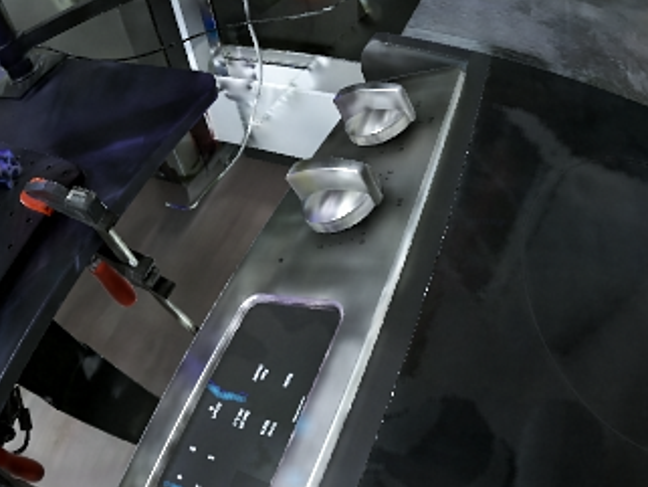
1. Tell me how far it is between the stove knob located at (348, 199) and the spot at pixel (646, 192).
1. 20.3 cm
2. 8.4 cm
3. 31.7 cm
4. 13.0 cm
1
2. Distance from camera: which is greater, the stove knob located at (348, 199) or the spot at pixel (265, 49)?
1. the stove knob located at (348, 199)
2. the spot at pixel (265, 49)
2
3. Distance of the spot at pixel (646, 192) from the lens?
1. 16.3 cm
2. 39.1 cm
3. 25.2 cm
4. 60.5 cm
3
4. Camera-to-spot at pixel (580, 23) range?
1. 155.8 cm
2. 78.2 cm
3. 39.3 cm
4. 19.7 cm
3
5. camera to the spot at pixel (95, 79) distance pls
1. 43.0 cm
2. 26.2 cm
1
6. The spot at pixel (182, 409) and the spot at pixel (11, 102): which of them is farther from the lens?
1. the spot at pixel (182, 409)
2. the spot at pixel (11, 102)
2
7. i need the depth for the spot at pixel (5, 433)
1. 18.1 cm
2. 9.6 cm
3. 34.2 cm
3
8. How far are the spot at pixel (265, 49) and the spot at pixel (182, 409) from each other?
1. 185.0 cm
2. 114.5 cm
2
